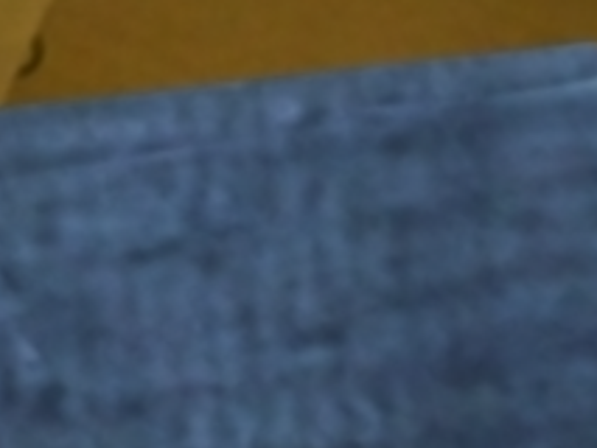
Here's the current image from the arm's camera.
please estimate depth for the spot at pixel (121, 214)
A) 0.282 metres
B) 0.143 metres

B

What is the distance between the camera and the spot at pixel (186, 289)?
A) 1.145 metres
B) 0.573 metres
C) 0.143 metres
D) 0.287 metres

C

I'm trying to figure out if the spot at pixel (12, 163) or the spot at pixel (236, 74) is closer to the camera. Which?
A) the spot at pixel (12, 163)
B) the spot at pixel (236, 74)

A

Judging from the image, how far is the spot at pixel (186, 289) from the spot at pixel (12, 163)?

0.019 metres

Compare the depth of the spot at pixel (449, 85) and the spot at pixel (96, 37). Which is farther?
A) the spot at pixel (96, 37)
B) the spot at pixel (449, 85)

A

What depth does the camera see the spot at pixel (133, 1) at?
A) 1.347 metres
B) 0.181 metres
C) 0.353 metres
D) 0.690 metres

C

